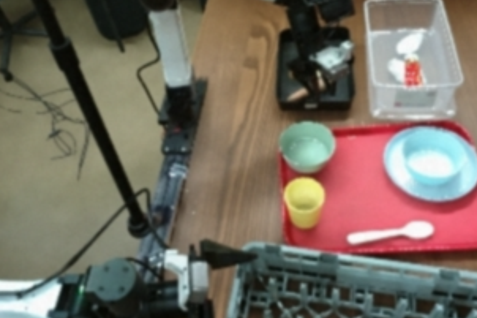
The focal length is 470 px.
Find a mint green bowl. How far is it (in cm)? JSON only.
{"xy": [302, 147], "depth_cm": 105.9}
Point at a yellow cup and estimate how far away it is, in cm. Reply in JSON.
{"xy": [299, 192], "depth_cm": 93.7}
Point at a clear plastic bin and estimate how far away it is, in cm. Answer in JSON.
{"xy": [446, 79], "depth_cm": 109.1}
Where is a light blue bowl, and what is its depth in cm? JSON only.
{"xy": [420, 147], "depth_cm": 100.5}
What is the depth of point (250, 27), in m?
1.385
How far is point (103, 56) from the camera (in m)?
2.630
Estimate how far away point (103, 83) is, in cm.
248.1
